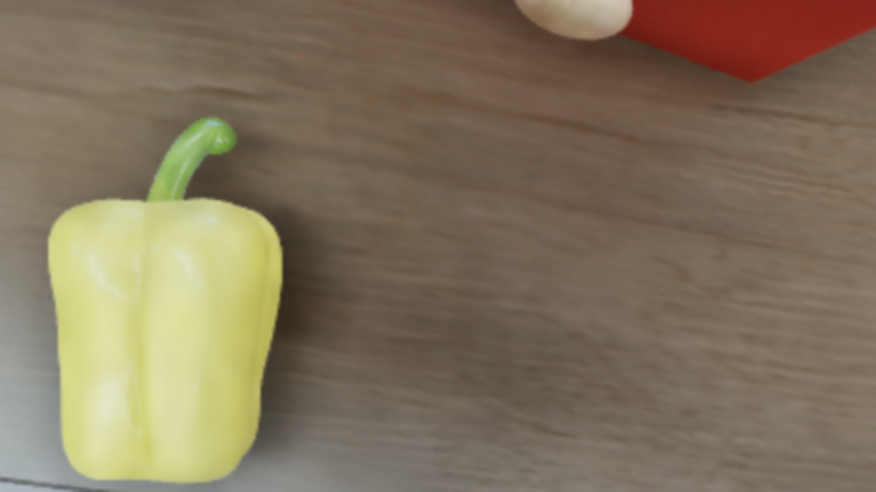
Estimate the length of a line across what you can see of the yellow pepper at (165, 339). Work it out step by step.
Real span ≈ 6.6 cm
Opposite edges: (165, 157), (165, 481)
Span in pixels = 481 − 157 = 324 px
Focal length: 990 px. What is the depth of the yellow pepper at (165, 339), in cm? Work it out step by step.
Distance = focal length × real span ÷ span in pixels = 990 × 6.6 ÷ 324 = 20.2 cm
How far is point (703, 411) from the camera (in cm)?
23.0
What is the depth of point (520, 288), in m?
0.233
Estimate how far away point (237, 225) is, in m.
0.195
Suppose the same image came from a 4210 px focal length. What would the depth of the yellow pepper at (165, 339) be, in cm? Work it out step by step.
Distance = focal length × real span ÷ span in pixels = 4210 × 6.6 ÷ 324 = 85.8 cm
